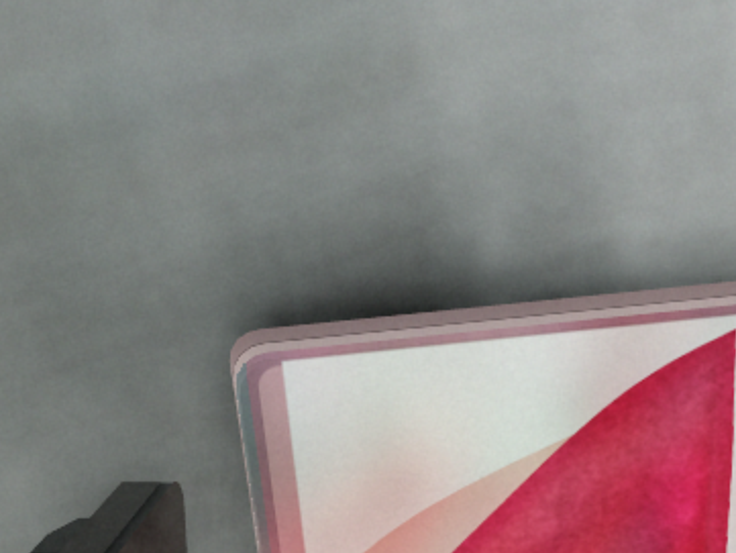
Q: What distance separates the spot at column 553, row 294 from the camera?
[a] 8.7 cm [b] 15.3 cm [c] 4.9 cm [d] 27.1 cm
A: b
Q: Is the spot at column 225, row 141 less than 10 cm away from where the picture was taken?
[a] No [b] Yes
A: a
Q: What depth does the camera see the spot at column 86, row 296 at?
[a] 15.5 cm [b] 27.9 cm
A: a
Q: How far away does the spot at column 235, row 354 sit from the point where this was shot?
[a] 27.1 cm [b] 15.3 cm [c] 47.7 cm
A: b
